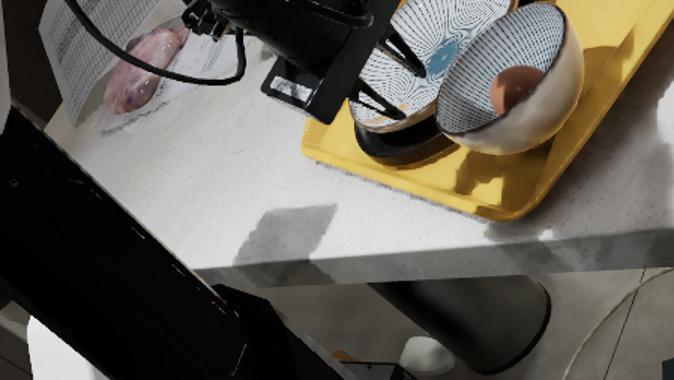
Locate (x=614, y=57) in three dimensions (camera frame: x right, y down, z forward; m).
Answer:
(0.185, -0.088, 0.753)

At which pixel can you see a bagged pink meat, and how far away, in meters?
[134,87], 1.530 meters

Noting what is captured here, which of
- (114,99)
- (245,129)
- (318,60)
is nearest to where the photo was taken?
(318,60)

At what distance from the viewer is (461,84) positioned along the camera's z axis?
2.736ft

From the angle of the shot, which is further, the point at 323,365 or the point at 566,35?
the point at 566,35

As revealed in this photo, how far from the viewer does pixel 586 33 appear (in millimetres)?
849

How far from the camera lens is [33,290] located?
48.5 centimetres

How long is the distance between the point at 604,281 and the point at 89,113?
0.917m

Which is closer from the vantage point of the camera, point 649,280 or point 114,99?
point 114,99

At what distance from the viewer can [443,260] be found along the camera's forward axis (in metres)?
0.843

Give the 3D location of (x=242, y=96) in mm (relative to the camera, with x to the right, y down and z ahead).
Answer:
(-109, -107, 1312)

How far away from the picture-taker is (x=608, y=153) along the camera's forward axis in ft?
2.454

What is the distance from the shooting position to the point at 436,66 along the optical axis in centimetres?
95.2

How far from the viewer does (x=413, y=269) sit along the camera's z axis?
2.894ft

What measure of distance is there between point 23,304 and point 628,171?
400 millimetres

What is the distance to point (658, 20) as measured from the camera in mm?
743

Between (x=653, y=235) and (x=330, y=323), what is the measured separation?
1494mm

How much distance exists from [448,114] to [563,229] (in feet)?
0.436
